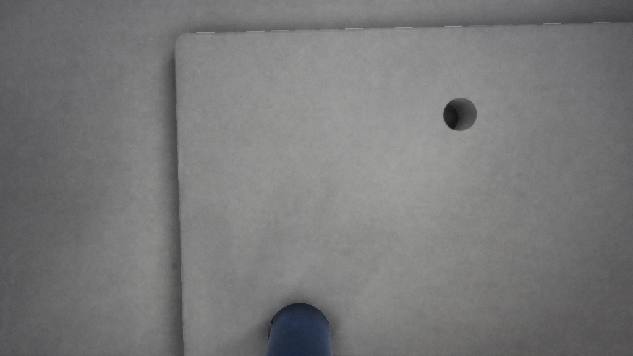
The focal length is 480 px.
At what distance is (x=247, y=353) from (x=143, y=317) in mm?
36

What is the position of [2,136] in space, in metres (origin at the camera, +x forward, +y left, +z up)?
(0.140, 0.092, 0.012)

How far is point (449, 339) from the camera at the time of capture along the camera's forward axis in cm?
13.0

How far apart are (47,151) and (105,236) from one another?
0.098 feet

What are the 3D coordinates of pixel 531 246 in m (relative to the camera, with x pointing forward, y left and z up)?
(0.130, -0.058, -0.019)

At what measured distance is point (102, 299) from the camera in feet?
0.466

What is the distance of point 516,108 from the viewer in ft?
0.421

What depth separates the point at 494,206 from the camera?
0.129m

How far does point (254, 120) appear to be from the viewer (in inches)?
5.01

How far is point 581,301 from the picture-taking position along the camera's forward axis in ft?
0.428

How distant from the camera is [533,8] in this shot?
0.141 meters

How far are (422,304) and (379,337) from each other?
0.015m

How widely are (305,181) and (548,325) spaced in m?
0.077

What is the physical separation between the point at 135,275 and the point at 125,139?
41 mm

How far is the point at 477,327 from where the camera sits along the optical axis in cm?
13.0

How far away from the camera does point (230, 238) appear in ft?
0.421

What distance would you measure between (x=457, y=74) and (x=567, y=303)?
6.9 centimetres

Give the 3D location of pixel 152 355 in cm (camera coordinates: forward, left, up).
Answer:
(14.3, 4.9, -5.3)
